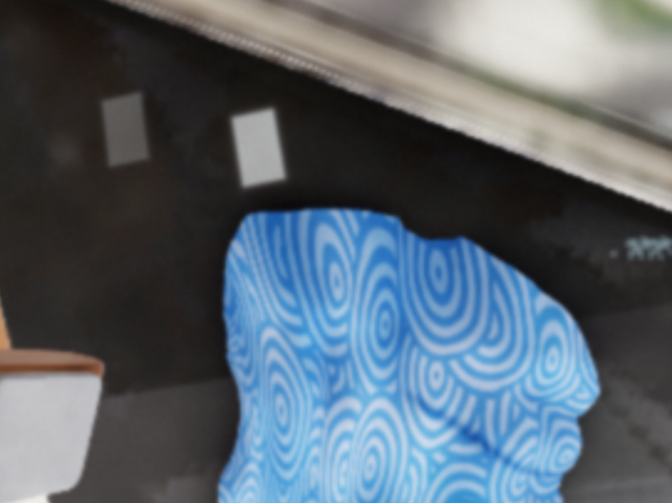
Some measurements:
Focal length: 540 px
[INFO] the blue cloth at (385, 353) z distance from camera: 17 cm
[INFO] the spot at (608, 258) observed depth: 18 cm
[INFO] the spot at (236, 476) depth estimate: 18 cm
